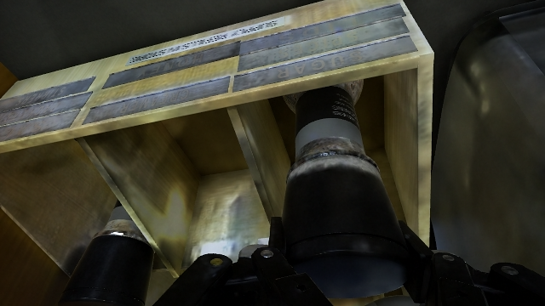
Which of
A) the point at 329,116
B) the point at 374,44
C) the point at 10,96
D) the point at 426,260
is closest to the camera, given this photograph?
the point at 426,260

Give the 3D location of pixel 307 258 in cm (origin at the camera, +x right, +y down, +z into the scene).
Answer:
(1.4, 4.1, 12.2)

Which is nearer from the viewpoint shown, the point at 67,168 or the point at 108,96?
the point at 108,96

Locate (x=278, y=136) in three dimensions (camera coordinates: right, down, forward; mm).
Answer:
(6, -15, 279)

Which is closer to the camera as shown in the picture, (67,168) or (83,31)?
(83,31)

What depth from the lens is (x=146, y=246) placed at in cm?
25.1

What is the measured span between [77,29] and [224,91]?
142 millimetres

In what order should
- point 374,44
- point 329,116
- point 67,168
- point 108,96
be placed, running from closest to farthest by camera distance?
1. point 374,44
2. point 329,116
3. point 108,96
4. point 67,168

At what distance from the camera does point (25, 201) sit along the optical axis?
24.6 cm

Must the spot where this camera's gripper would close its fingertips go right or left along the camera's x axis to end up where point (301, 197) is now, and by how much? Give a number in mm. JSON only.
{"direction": "left", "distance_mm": 19}

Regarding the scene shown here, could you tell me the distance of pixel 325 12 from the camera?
193 millimetres

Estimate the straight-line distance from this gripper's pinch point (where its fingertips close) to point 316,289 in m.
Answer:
0.08

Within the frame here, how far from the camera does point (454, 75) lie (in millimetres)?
216

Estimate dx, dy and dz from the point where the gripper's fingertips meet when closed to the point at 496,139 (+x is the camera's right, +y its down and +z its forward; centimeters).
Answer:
(9.0, -5.0, 0.5)

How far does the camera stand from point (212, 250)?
0.28 meters

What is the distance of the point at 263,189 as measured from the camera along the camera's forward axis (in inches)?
7.98

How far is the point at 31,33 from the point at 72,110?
0.278 feet

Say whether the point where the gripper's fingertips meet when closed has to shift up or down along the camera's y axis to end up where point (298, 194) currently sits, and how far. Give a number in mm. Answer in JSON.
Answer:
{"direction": "up", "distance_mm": 24}

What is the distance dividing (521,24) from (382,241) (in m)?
0.17

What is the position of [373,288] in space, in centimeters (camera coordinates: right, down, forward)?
(4.6, 6.2, 14.4)

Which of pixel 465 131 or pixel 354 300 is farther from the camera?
pixel 354 300

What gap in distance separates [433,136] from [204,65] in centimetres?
22.7

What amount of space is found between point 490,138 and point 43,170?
329 millimetres

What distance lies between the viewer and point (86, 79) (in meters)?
0.22

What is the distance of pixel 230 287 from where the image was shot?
109 millimetres

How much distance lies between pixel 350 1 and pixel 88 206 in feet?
0.96

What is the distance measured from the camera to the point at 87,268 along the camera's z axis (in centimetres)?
22.3
